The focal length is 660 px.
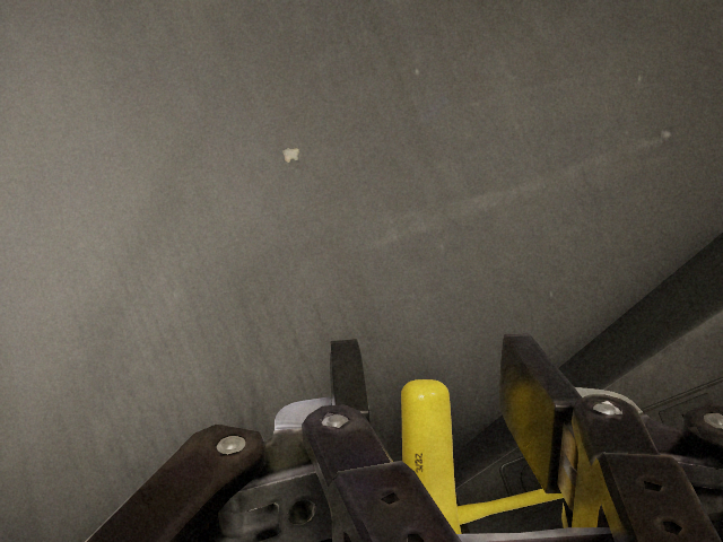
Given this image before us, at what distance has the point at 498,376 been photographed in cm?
21.3

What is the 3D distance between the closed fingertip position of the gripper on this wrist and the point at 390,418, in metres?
0.039

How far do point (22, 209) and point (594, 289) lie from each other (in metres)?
0.182

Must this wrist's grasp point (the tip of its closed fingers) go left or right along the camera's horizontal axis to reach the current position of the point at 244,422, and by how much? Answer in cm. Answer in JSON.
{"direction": "left", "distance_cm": 5.0}

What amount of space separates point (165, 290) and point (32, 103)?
66mm

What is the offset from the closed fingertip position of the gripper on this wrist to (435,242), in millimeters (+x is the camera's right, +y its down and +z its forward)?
(7, -34, 48)

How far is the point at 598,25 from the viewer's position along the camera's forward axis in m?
0.252

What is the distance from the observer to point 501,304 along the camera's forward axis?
21.8 cm

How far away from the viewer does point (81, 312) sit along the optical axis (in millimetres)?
183

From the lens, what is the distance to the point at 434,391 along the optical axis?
0.582 feet

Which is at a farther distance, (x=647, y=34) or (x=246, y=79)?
(x=647, y=34)

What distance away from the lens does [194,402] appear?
0.186 metres

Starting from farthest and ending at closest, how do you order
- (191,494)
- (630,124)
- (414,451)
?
(630,124) → (414,451) → (191,494)

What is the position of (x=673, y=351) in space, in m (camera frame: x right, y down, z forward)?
(0.095, 0.024, 0.200)

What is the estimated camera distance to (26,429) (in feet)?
0.569

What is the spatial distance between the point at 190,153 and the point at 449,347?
0.100 meters

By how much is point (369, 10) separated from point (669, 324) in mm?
143

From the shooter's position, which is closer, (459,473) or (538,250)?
(459,473)

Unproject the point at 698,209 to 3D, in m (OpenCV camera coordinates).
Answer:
(0.126, -0.023, 0.248)

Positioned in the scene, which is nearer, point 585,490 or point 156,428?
point 585,490

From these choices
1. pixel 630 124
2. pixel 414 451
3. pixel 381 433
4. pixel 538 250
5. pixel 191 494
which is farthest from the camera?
pixel 630 124

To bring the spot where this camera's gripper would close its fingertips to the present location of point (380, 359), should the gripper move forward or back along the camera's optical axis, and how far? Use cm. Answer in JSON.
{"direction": "forward", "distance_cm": 3.5}

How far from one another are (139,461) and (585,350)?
143mm

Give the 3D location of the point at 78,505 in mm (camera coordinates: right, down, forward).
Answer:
(-74, 62, 173)

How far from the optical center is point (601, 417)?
11.9cm

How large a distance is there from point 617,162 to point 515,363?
4.81 inches

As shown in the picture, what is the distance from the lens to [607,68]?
249mm
